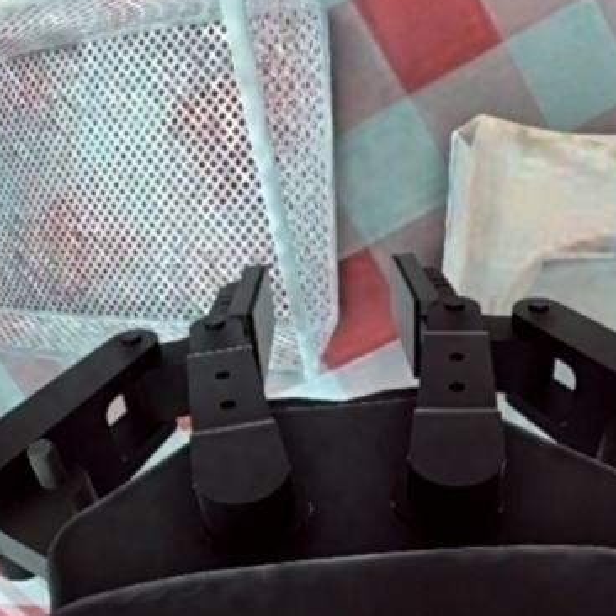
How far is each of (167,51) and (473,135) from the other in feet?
0.365

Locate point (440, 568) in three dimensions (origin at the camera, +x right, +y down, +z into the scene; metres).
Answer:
(0.008, 0.016, 0.028)

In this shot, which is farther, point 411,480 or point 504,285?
point 504,285

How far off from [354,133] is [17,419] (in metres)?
0.142

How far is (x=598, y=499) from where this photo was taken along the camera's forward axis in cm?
5.9

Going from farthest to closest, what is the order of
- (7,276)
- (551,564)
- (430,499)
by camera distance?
(7,276), (430,499), (551,564)

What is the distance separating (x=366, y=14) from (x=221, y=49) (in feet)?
0.172

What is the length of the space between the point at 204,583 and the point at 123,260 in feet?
0.645

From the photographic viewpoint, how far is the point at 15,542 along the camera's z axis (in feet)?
0.220

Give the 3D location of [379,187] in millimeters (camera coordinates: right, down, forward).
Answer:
(26, -43, 182)

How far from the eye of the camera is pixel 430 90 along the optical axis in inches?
6.48

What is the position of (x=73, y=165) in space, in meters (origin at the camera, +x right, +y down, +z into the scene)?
(-0.098, -0.056, 0.195)

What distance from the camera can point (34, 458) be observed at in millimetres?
75

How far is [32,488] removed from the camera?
0.078 m

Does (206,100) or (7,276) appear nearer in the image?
(206,100)

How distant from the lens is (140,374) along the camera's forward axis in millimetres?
106

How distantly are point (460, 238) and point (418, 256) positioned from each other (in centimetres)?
3.0

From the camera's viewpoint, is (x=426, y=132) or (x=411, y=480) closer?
(x=411, y=480)

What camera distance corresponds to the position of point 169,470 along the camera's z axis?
0.074 m

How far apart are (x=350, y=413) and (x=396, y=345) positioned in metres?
0.126

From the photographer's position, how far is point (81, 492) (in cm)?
7.9

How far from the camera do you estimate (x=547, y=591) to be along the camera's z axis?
0.083 ft

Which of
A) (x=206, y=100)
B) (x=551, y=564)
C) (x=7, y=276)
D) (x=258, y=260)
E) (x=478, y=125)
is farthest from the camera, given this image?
(x=7, y=276)
